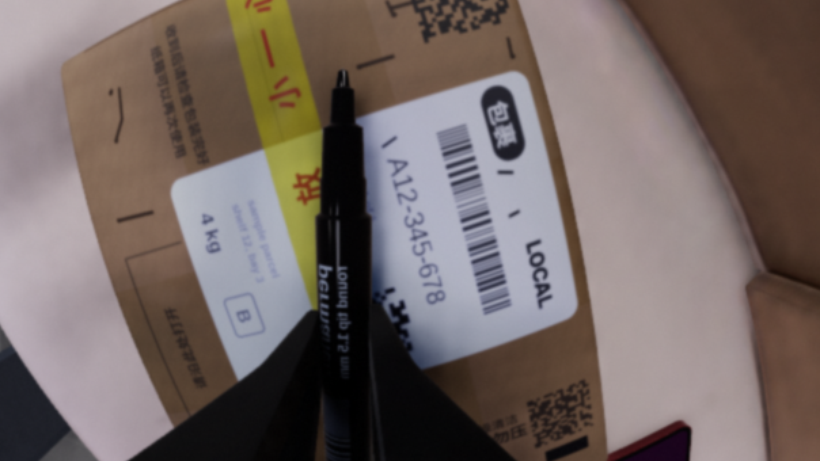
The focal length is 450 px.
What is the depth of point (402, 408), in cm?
6.3
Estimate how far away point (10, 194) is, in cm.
22.8
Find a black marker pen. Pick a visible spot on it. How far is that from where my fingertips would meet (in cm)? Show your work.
Where the fingertips would meet: at (345, 325), depth ≈ 11.7 cm
Black marker pen: at (349, 240), depth ≈ 10.6 cm
Forward = object depth - fingertip depth = 10.6 - 11.7 = -1.1 cm
Right of the fingertips ≈ 0.2 cm
Down from the fingertips ≈ -2.4 cm
Straight-line distance = √(forward² + right² + down²) = √((-1.1)² + 0.2² + (-2.4)²) = 2.6 cm
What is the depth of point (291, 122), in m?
0.12
